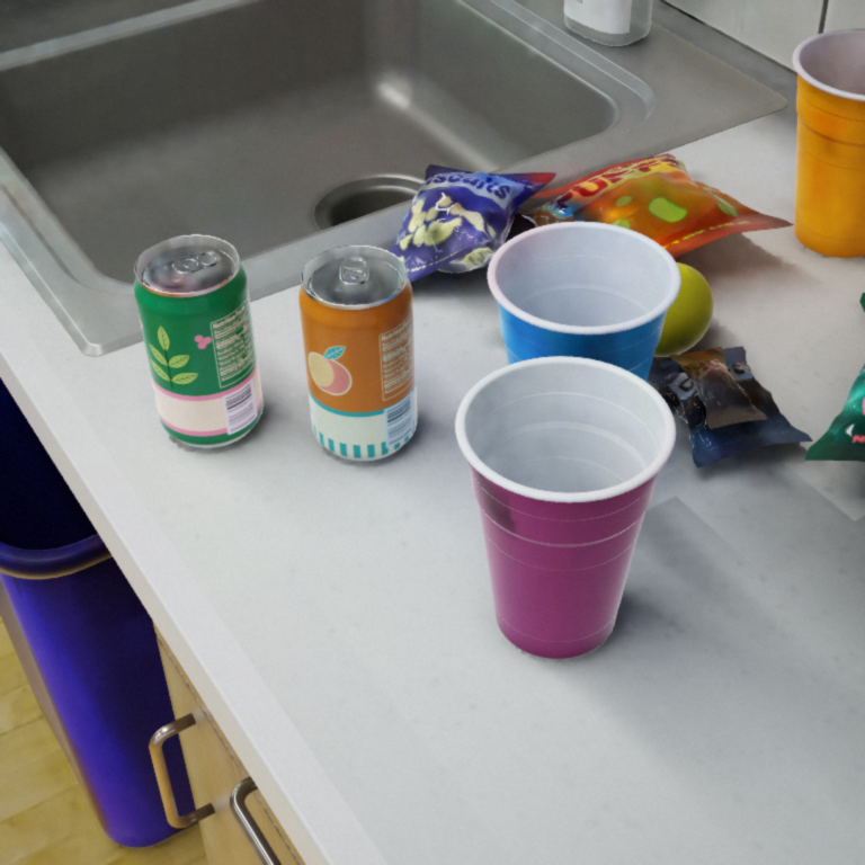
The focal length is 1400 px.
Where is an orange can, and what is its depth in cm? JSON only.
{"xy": [368, 320], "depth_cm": 68.8}
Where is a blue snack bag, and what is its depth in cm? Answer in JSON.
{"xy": [467, 211], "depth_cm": 85.5}
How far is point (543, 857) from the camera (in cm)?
57.1
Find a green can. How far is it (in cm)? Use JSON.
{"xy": [197, 390], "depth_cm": 73.1}
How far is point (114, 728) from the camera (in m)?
1.395
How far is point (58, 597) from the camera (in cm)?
124.6
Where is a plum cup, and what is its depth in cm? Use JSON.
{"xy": [605, 453], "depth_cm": 64.1}
